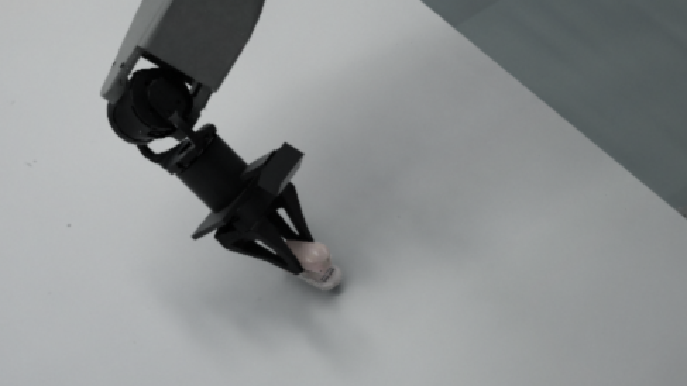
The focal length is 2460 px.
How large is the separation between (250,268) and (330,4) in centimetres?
38.6

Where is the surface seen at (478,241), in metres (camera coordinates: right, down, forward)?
(0.133, 0.048, 2.418)

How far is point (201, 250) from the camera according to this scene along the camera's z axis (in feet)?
8.124

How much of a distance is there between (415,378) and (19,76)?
655mm

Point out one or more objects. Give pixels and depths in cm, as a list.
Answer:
- small pale pink fastener (322, 268): 238.2 cm

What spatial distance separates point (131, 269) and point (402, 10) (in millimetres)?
438

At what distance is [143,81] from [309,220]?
25.4 cm

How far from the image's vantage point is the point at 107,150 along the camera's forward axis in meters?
2.601

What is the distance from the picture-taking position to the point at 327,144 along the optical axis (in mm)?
2549

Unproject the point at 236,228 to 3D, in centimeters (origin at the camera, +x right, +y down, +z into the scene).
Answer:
(-10.3, 3.5, 236.7)

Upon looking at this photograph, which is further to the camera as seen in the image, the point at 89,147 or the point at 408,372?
the point at 89,147

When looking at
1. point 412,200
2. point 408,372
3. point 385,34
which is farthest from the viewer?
point 385,34

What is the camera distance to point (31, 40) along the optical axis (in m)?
2.746

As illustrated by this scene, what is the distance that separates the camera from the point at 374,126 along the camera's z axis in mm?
2555

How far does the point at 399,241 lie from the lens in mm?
2436

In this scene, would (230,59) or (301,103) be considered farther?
(301,103)

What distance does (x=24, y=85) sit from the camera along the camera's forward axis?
106.13 inches

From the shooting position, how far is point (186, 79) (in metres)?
2.404
